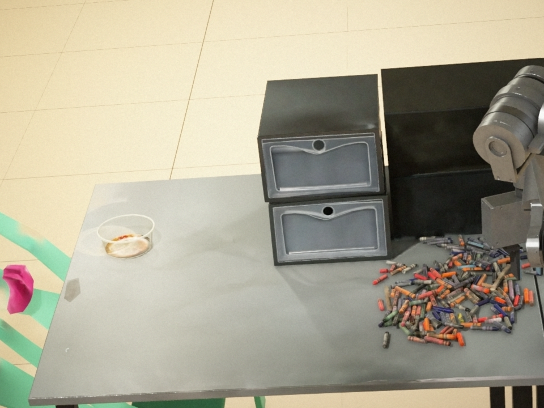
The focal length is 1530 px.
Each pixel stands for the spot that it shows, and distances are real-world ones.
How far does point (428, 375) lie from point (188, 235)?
29.76 inches

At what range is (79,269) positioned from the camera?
317.0 cm

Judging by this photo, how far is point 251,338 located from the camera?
2869mm

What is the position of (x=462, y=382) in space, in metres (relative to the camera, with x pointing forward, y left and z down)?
(2.684, -0.333, 0.313)

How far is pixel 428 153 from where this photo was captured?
3.05 metres

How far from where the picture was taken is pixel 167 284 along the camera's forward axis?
3.08 m

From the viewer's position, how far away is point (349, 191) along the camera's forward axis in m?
3.01

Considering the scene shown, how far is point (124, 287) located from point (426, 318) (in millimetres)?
633

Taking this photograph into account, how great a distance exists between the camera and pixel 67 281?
3127 mm

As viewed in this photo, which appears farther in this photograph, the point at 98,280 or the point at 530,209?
the point at 98,280

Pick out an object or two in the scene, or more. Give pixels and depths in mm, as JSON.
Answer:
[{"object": "clear container", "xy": [119, 241], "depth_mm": 3157}]

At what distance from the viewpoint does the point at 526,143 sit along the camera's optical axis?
87.20 inches

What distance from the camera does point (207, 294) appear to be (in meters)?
3.03

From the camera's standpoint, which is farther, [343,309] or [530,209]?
[343,309]

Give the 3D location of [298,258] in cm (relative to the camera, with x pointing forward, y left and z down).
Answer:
(309.0, -5.4, 11.0)

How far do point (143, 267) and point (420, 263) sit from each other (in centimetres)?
56.8

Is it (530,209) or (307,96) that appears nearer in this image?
(530,209)

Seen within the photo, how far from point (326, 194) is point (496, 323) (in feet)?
1.42
